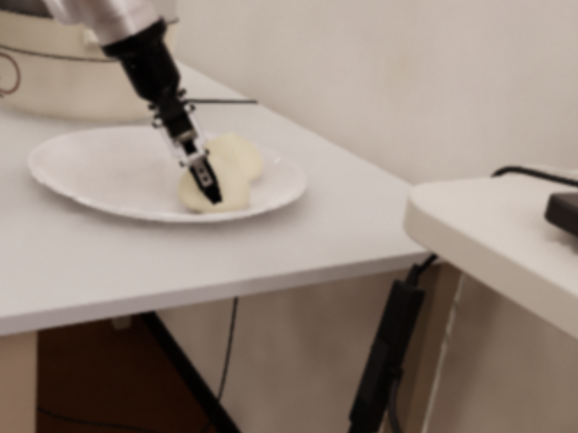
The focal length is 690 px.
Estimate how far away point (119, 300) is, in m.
0.554
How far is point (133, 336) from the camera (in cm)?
184.2
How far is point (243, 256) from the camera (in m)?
0.654
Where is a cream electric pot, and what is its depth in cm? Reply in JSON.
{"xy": [31, 96], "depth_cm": 99.8}
